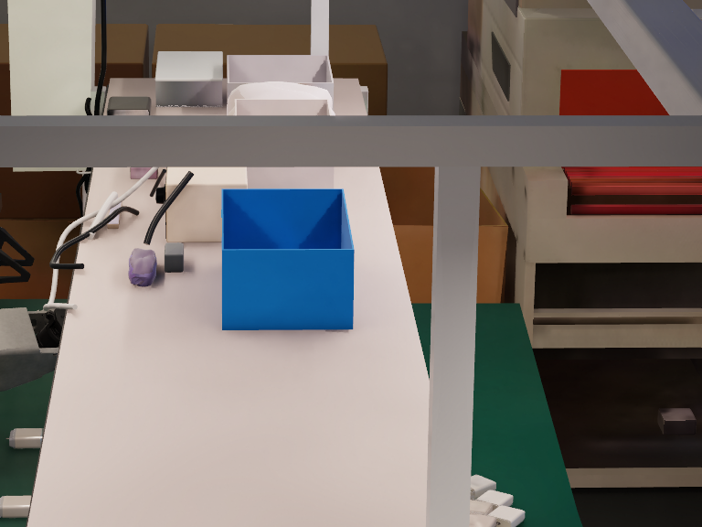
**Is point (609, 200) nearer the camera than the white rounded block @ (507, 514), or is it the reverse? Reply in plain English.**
Depth-wise, of point (609, 200) and the white rounded block @ (507, 514), the nearer is the white rounded block @ (507, 514).

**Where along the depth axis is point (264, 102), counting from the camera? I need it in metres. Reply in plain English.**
The estimated depth of point (264, 102) from the camera is 3.52 m.

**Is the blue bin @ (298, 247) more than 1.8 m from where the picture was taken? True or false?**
True.

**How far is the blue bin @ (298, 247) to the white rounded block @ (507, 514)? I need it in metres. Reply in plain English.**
The estimated distance from the white rounded block @ (507, 514) to the blue bin @ (298, 247) is 0.53 m.

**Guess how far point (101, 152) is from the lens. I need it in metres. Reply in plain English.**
From the look of it, point (101, 152) is 1.67 m from the camera.

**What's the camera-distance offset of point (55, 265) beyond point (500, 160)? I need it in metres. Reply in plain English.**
Along the optical axis, point (55, 265) is offset behind point (500, 160) by 1.43 m.

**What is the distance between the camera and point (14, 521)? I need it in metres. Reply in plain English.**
The scene depth at point (14, 521) is 3.36 m.

